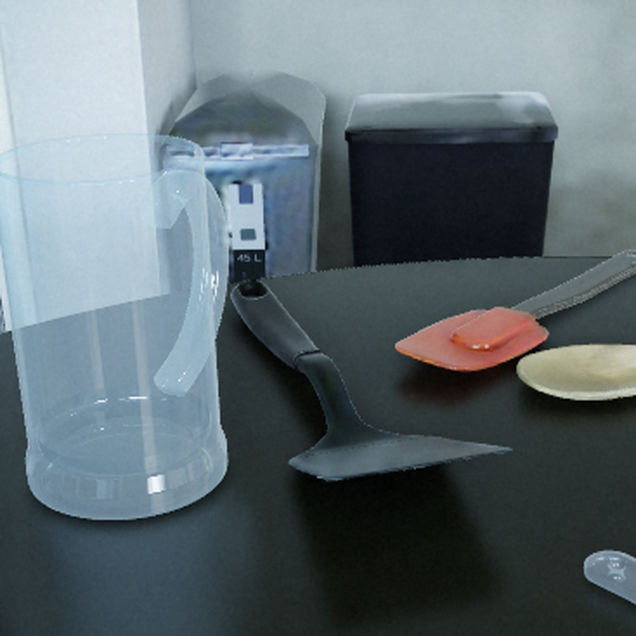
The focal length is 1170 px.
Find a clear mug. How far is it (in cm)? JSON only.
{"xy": [97, 259], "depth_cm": 46.1}
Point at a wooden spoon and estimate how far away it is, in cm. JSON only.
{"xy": [555, 376], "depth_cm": 62.1}
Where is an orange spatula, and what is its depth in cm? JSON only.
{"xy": [519, 333], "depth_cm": 67.4}
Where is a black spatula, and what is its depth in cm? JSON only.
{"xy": [350, 454], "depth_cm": 53.7}
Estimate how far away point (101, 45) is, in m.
1.821
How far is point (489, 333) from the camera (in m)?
0.664
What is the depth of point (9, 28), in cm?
181.9
